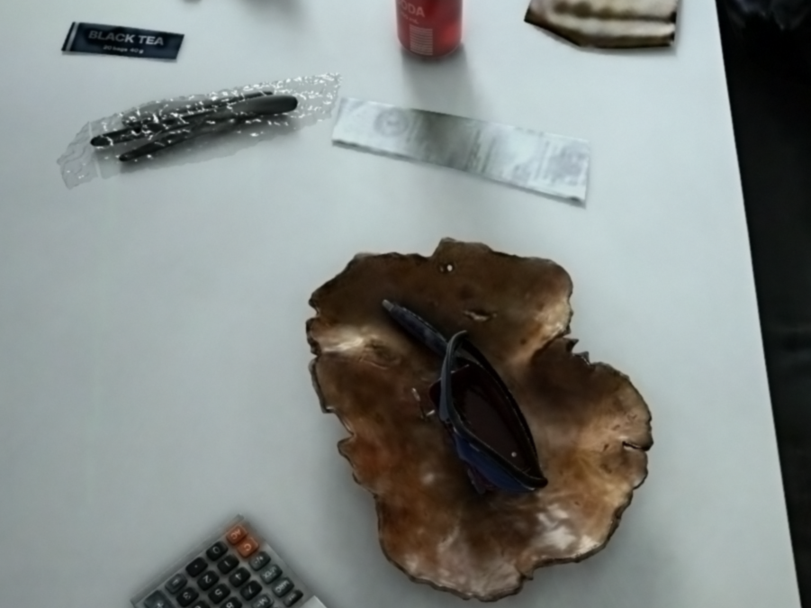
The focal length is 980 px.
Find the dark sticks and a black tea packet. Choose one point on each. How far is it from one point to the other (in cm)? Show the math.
Dark sticks: at (219, 124), depth ≈ 91.3 cm
Black tea packet: at (148, 47), depth ≈ 96.3 cm
Difference in the image plane ≈ 12.4 cm
Depth difference = 96.3 - 91.3 = 5.0 cm
Total distance = √(difference in the image plane² + depth difference²) = √(12.4² + 5.0²) = 13.4 cm
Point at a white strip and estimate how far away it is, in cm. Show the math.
Location: (536, 159)
Edges: (338, 111), (587, 172)
Size in pixels = √((587 - 338)² + (172 - 111)²) = 256 px
Real size ≈ 24.9 cm
Distance = focal length × real size / size in pixels = 980 × 24.9 / 256 = 95.3 cm
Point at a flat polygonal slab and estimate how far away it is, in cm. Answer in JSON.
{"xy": [645, 5], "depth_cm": 103.6}
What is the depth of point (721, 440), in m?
0.818
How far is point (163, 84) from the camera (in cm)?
94.6
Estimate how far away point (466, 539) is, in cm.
73.8
